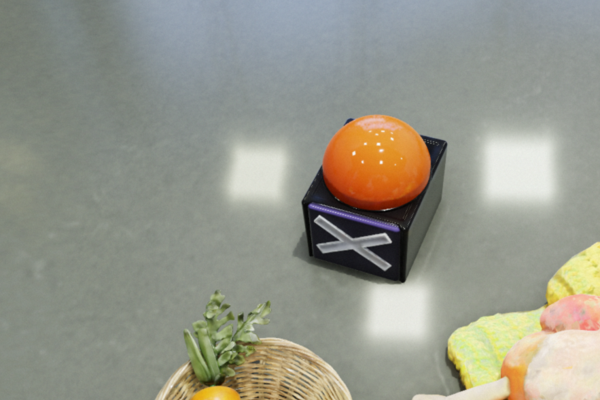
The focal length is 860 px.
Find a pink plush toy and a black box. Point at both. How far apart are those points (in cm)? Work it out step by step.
Pink plush toy: pixel (571, 394), depth ≈ 58.8 cm
Black box: pixel (369, 217), depth ≈ 70.3 cm
Difference across the image ≈ 18.9 cm
Depth difference = 70.3 - 58.8 = 11.5 cm
Straight-line distance = √(difference across the image² + depth difference²) = √(18.9² + 11.5²) = 22.1 cm
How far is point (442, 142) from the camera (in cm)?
74.7
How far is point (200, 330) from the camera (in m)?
0.642
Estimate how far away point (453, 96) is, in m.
0.886
